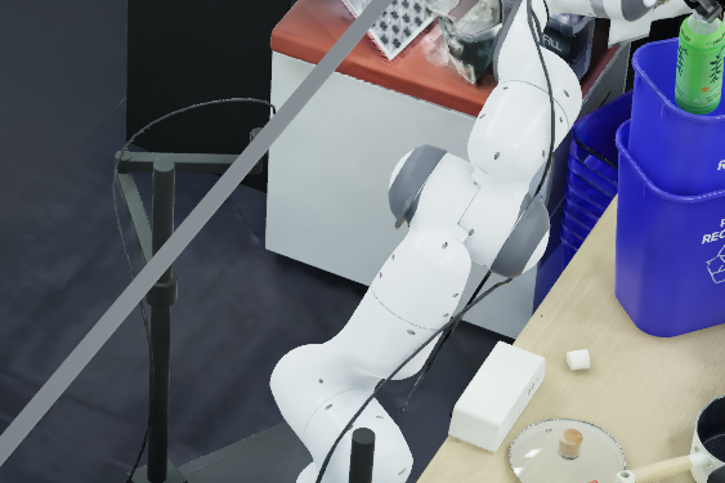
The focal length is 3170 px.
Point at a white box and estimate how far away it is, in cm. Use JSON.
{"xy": [504, 381], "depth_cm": 467.5}
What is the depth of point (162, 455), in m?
4.55
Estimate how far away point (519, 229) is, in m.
4.05
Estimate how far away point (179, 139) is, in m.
6.26
